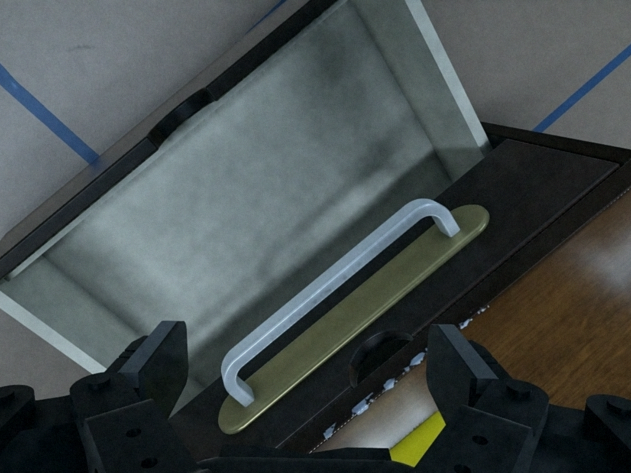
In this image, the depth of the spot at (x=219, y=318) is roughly 0.40 meters.
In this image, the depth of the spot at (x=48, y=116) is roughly 0.32 meters.
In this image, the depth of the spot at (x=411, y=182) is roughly 0.42 meters.
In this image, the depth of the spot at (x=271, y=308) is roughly 0.42 meters.
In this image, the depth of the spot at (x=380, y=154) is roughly 0.40 meters.
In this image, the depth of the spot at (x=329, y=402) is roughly 0.24 meters.
